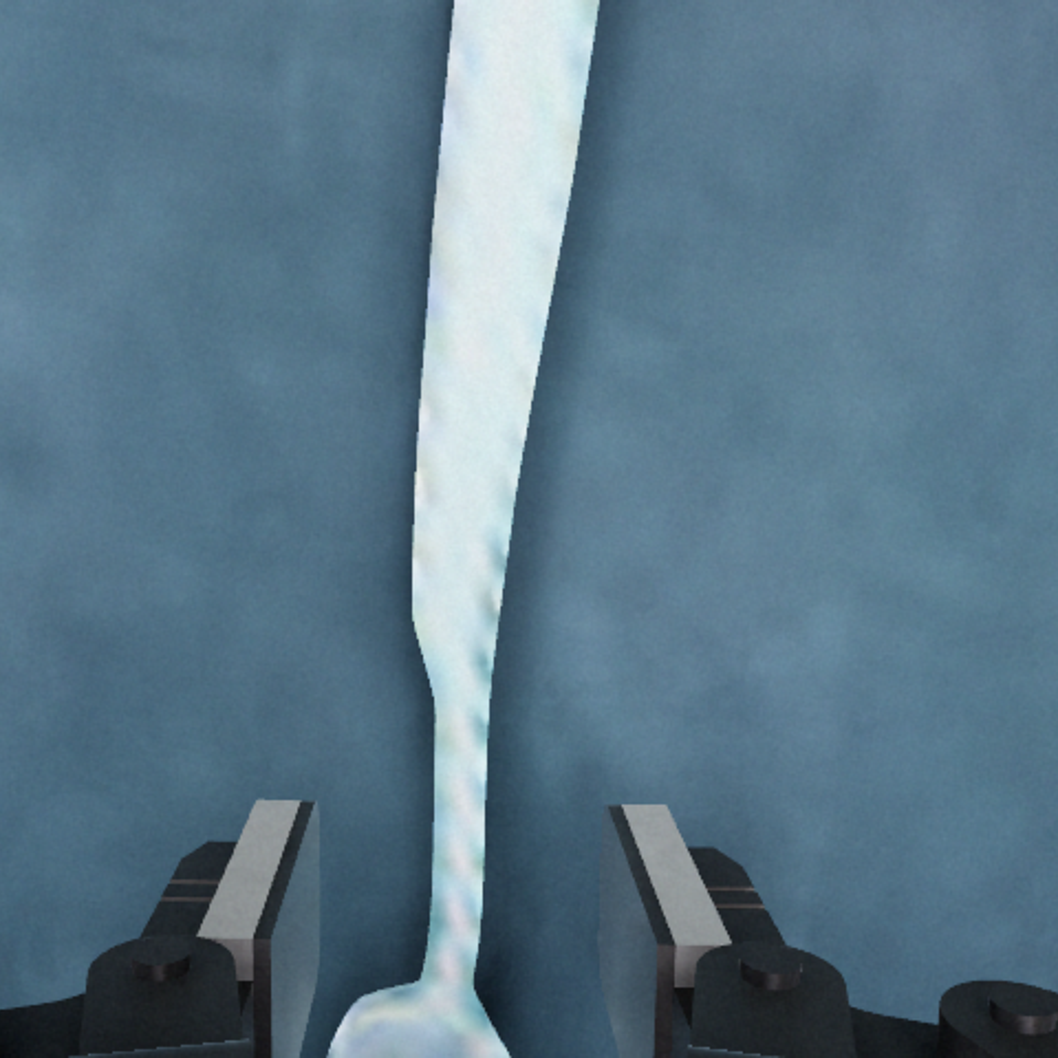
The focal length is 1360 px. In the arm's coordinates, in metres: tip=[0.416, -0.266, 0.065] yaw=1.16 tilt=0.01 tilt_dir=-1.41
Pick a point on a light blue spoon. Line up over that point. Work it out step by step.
Light blue spoon: pixel (536, 89)
Where the gripper would land: (460, 816)
Error right in the image ≈ 0.008 m
Error up in the image ≈ 0.092 m
Image right, in the arm's axes = (cos(yaw), sin(yaw)) = (cos(1.16), sin(1.16)) = (0.399, 0.917)
Image up, in the arm's axes = (-sin(yaw), cos(yaw)) = (-0.917, 0.399)
Move = error right × image right + error up × image up = 0.008 × (0.399, 0.917) + 0.092 × (-0.917, 0.399) = (-0.081, 0.044) m
Target = tip + move = (0.416, -0.266) + (-0.081, 0.044) = (0.335, -0.222) m
Distance to move = √((-0.081)² + 0.044²) = 0.092 m
Lined up before moving (within 0.02 m)? 0.092 ≥ 0.02, so no
